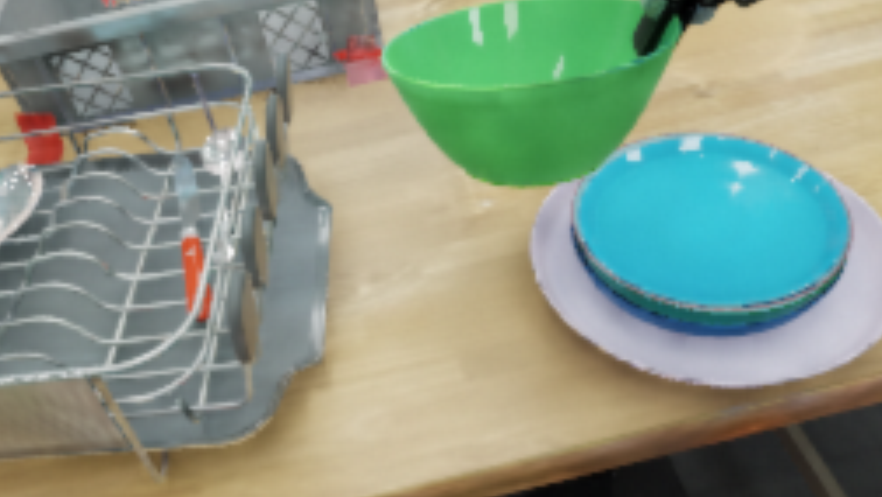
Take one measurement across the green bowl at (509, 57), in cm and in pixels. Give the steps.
Physical span ≈ 12.7 cm
Edge pixels: (409, 109), (664, 73)
Span in pixels = √((664 - 409)² + (109 - 73)²) = 258 px
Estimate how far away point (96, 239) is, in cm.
64.8
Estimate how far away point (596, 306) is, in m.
0.549
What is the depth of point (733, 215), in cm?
55.7
